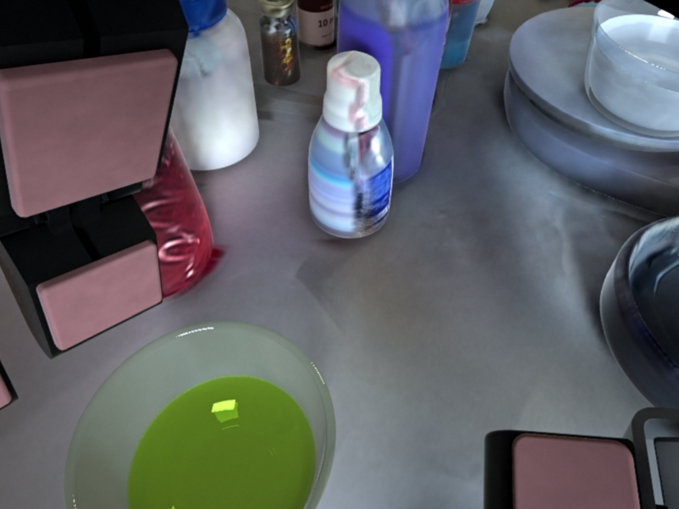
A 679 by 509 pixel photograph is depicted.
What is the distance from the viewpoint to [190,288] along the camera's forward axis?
213 millimetres

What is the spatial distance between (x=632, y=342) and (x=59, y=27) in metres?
0.191

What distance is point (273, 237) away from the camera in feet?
0.756

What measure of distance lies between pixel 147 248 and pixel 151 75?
4.6 cm

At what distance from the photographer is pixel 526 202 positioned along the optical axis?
247mm

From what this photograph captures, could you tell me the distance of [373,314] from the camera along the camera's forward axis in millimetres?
206

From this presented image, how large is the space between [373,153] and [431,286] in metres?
0.066

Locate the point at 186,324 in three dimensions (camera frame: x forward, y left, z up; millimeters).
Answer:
(202, 63, -29)

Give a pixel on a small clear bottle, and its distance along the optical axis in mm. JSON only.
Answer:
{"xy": [355, 202], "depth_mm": 209}

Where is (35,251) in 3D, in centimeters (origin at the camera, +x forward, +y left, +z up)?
(9.5, 5.8, 0.1)

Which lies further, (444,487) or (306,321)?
(306,321)

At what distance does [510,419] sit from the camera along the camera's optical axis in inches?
7.07

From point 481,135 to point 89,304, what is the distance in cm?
23.9

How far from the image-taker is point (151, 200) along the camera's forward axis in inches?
6.66

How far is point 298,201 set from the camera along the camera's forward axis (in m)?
0.245

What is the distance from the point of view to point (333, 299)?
0.210 metres

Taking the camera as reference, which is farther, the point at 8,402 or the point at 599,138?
the point at 599,138

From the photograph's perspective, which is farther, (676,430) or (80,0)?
(676,430)
